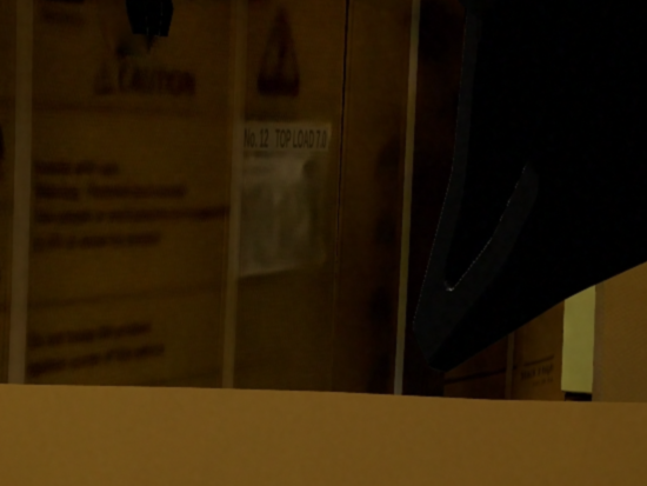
Does the gap between the lens and the point at column 144, row 425 exceed 1.5 m? Return JSON. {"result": false}
ok so the point at column 459, row 428 and the point at column 333, row 197, which one is further away from the camera in this shot
Return JSON. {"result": "point at column 333, row 197"}
How distant is the point at column 144, row 425 from the point at column 407, row 343? Answer in metres. Return JSON. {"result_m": 1.00}
At what distance from the camera does the point at column 274, row 451 appear? Answer in metres. Return JSON. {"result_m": 0.75}
I need to know which is nearer the camera, the point at column 229, row 291 or the point at column 407, row 343. Return JSON. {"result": "point at column 229, row 291"}
Along the viewing direction, how far away is the point at column 292, row 243? Answer in metres. Return JSON. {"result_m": 1.54}
How far from the point at column 459, row 428 is the point at column 333, row 197? Answer in metres. Return JSON. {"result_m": 0.85}
